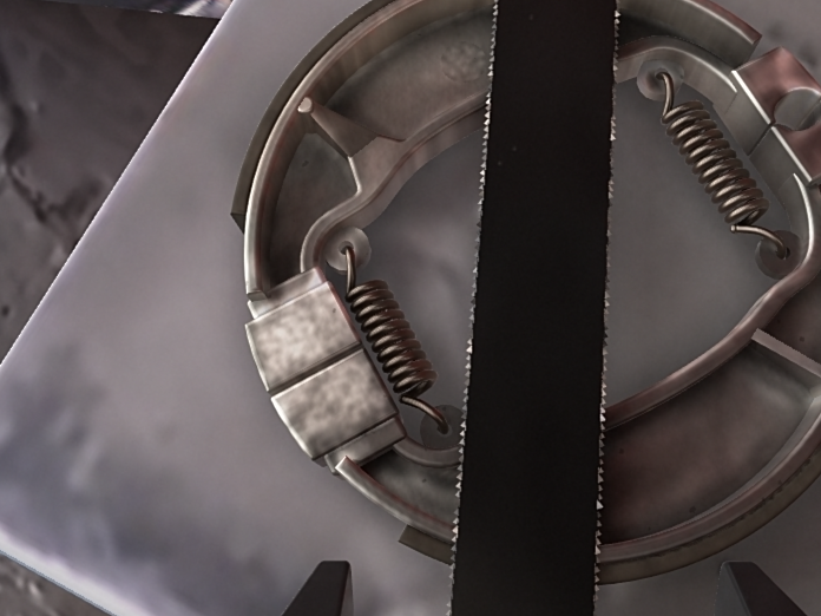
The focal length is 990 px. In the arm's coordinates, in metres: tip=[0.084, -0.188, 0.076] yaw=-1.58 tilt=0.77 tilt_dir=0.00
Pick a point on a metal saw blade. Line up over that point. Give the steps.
Metal saw blade: at (547, 300)
Spot straight below the gripper: (524, 584)
Offset right in the image: about 0.006 m
Offset up in the image: about 0.046 m
Image right, in the arm's axes = (cos(yaw), sin(yaw)) = (cos(-1.58), sin(-1.58)) = (-0.009, -1.000)
Image up, in the arm's axes = (-sin(yaw), cos(yaw)) = (1.000, -0.009)
Move = offset right * image right + offset up * image up = 0.006 * (-0.009, -1.000) + 0.046 * (1.000, -0.009) = (0.046, -0.006) m
New position = tip + move = (0.084, -0.188) + (0.046, -0.006) = (0.130, -0.194) m
Distance to move = sqrt(0.046^2 + (-0.006)^2) = 0.046 m
Lined up before the move (within 0.02 m)? 0.046 >= 0.02, so no
